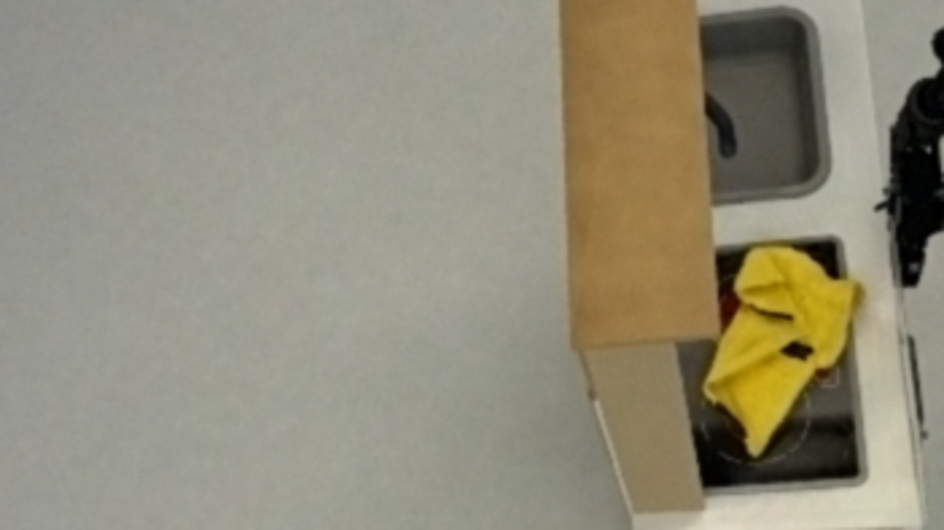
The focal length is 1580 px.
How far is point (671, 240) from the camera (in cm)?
120.0
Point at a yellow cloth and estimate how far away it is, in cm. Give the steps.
Pixel: (767, 310)
Edges: (739, 424), (812, 261)
Apparent size = sqrt((812 - 739)^2 + (424 - 261)^2) = 179 px
Actual size ≈ 18.9 cm
Depth = focal length * actual size / apparent size = 1580 * 18.9 / 179 = 166.8 cm
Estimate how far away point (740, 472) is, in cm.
157.5
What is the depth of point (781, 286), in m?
1.612
